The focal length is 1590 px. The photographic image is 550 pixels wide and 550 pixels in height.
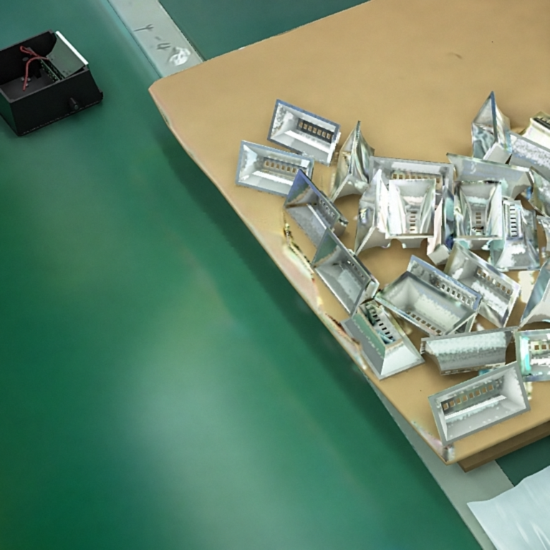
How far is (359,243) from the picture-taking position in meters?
1.149

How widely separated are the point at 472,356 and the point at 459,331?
0.127ft

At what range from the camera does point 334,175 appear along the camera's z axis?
121.4 cm

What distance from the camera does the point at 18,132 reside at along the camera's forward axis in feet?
4.483

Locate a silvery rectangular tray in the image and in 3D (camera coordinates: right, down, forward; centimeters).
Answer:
(511, 384), at (15.1, 7.0, 101.5)

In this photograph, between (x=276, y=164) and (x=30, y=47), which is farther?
(x=30, y=47)

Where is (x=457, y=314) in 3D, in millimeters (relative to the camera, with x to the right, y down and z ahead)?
(123, 27, 1066)

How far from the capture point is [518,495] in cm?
101.7

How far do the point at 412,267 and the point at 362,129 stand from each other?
193mm

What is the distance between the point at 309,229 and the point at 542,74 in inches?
10.05

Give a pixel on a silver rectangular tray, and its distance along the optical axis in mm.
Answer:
(254,164), 1220 mm

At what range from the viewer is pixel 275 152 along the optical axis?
3.929 ft

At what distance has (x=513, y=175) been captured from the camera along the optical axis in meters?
1.154

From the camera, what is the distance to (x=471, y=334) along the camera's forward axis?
103.2 centimetres

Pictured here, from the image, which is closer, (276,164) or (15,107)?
(276,164)

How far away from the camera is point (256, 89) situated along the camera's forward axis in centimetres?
130.7

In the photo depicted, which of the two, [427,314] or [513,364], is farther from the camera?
[427,314]

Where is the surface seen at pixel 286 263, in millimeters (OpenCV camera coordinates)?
(9, -9, 1147)

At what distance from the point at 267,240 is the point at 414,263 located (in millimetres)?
127
